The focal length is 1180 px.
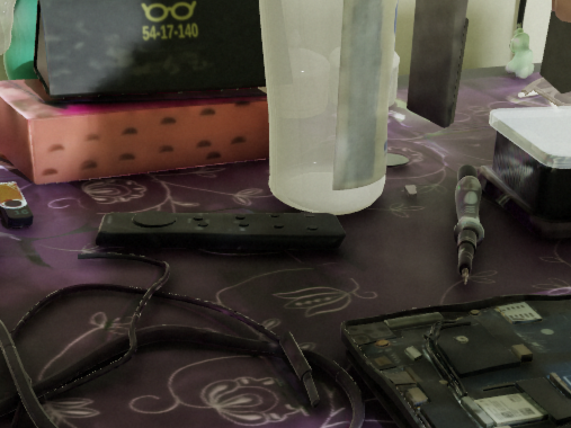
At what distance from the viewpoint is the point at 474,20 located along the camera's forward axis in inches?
41.33

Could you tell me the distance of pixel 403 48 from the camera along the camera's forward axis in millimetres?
1034

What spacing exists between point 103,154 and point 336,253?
0.18 m

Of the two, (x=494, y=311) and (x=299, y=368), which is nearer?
(x=299, y=368)

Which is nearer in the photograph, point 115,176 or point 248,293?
point 248,293

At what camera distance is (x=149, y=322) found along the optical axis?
22.94 inches

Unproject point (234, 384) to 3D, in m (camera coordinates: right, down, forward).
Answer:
(-0.023, 0.077, 0.531)

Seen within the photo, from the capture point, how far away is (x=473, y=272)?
2.138 feet

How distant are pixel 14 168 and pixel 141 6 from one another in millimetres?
136

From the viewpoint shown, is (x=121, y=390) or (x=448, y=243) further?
(x=448, y=243)

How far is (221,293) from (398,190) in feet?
0.61

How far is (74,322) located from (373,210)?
0.734 feet

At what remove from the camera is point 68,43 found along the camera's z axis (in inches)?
29.83

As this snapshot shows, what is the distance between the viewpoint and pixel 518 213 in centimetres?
71.3

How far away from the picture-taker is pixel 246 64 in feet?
2.59

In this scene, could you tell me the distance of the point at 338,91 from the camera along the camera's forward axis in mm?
676

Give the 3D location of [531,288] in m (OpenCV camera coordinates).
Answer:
(0.130, 0.040, 0.633)
